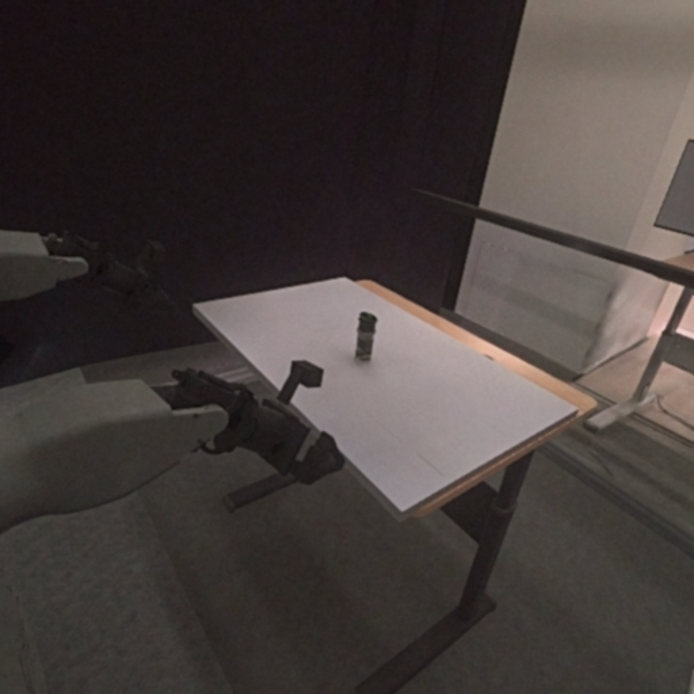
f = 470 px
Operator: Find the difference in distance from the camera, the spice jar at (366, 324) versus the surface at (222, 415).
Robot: Just about 488 mm.
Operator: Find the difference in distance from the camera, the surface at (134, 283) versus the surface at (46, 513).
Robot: Just about 540 mm.
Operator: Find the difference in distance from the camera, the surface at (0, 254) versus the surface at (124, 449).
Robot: Just about 331 mm.
